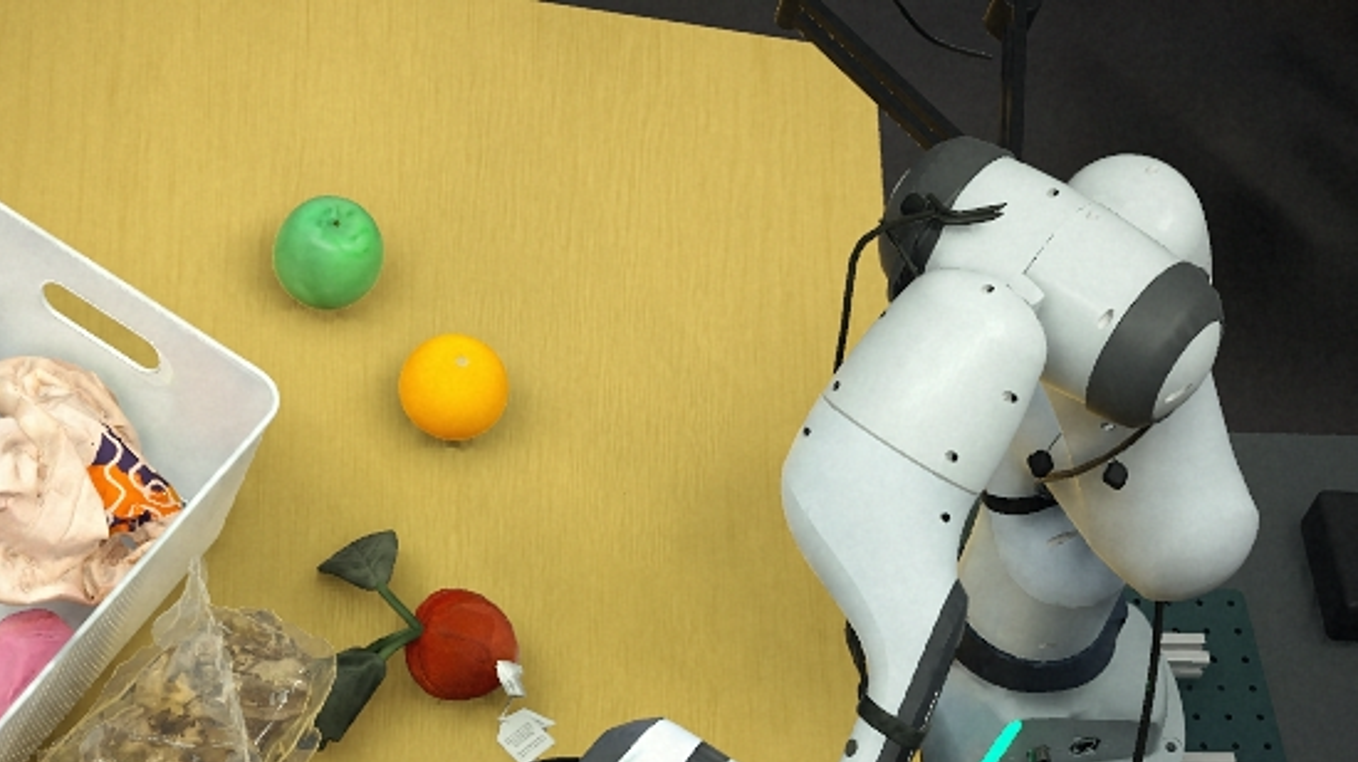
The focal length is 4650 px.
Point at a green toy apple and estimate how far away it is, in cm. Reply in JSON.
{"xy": [325, 258], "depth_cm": 329.6}
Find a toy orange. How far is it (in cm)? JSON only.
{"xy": [431, 389], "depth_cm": 326.5}
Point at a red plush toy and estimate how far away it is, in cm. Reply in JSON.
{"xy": [468, 629], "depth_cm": 313.1}
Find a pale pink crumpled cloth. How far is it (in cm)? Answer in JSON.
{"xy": [82, 458], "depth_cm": 311.3}
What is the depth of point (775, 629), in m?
3.282
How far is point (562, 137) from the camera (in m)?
3.501
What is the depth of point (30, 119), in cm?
338.8
